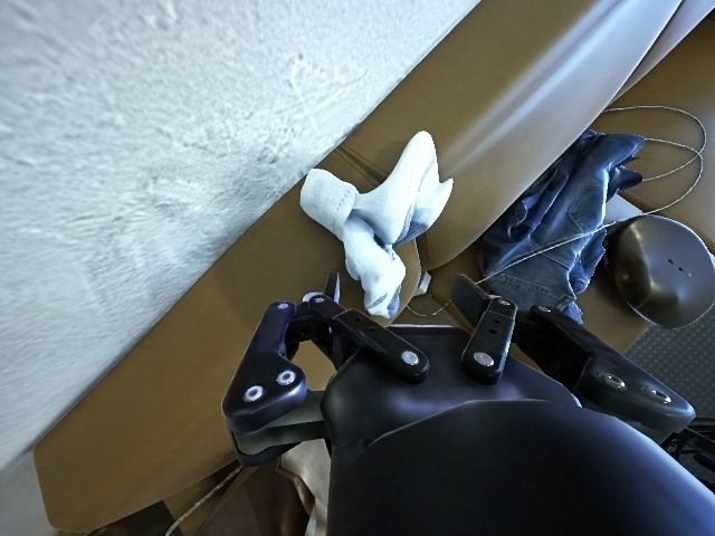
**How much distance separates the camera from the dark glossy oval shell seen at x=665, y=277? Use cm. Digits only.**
46.6

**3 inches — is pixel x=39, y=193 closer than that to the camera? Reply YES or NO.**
NO.

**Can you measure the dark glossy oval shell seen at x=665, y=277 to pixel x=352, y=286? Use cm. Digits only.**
72.1

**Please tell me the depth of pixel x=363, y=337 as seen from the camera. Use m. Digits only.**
0.079

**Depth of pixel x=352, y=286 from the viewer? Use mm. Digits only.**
260

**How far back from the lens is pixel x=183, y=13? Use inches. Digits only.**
4.2

